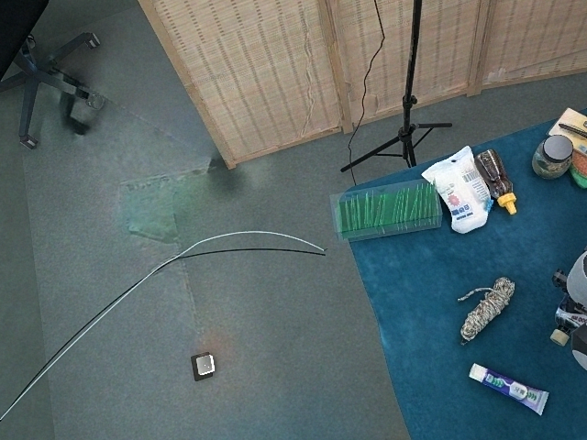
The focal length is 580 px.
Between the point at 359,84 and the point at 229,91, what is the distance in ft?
1.596

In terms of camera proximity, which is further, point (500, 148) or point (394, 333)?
point (500, 148)

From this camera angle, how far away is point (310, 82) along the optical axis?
2.042 meters

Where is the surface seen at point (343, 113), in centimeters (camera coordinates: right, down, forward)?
(19.4, -41.6, 227.2)

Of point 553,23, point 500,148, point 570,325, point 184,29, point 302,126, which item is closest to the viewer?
point 570,325

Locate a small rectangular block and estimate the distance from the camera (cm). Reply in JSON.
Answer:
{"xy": [200, 368], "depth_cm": 218.3}

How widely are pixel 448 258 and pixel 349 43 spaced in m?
0.860

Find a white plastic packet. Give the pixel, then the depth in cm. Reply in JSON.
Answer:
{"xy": [465, 189], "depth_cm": 140.0}

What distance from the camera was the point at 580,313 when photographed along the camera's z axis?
1181 mm

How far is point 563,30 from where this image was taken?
2.044m

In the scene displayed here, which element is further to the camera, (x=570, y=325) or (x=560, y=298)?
(x=560, y=298)

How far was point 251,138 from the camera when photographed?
2301 millimetres

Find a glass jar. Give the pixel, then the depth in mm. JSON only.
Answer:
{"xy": [543, 167], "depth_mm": 1363}

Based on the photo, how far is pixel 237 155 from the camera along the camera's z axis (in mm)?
2394

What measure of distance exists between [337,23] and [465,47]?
544 millimetres

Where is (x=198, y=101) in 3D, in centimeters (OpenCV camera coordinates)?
(-31.8, -39.8, 195.8)

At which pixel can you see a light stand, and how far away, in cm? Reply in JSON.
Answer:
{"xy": [406, 126], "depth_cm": 185.4}

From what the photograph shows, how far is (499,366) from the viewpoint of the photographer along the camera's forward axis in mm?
1297

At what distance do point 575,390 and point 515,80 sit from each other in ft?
4.635

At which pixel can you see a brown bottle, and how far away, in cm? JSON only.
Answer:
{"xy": [490, 166], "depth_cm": 139.0}

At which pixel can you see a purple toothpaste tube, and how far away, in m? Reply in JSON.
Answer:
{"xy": [516, 389], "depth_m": 1.250}

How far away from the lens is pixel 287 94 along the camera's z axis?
6.817 ft

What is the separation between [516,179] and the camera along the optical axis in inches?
56.20
